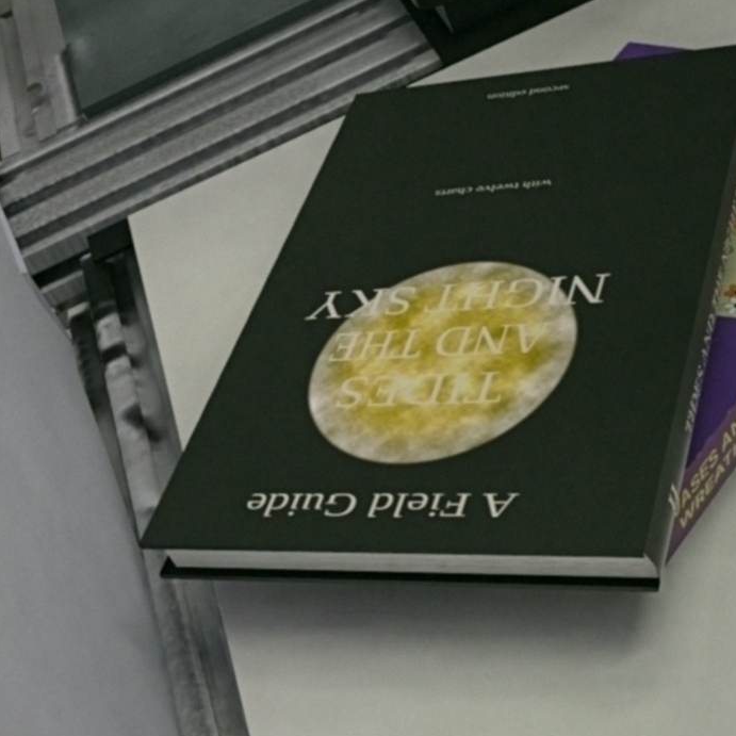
From where the camera is, is the surface at x=472, y=669 the more distant one compared to the surface at x=44, y=435? Reply YES or NO. -> NO
Compute the depth of the surface at x=216, y=459 in camera coordinates. Reply in plain English. -> Around 464 mm.
As seen in the photo, which lies farther from the camera: the surface at x=582, y=365 or the surface at x=721, y=48? Reply in plain English. -> The more distant is the surface at x=721, y=48.
